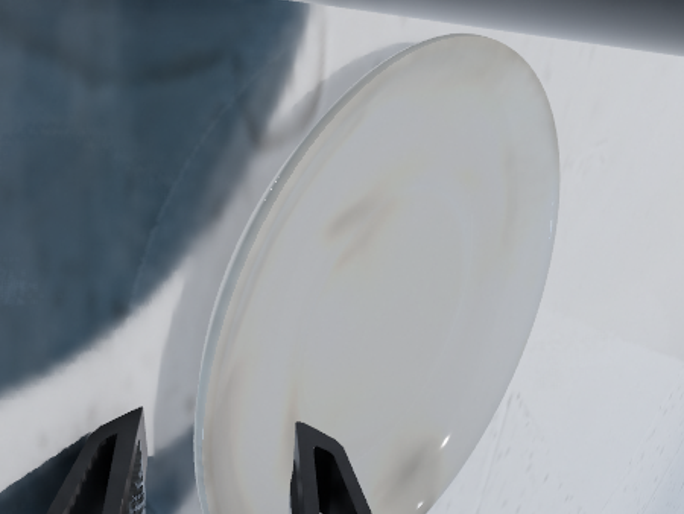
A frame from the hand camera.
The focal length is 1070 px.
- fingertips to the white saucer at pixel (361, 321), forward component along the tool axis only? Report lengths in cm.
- 3.8 cm
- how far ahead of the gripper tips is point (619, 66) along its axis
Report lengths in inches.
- 4.8 in
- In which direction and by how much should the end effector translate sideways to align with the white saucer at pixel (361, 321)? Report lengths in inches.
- Right 1.0 in
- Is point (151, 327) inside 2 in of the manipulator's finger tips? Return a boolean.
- True
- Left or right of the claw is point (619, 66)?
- Right
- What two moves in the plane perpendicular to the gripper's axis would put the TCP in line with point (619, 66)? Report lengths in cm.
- Right 9.6 cm, up 2.9 cm
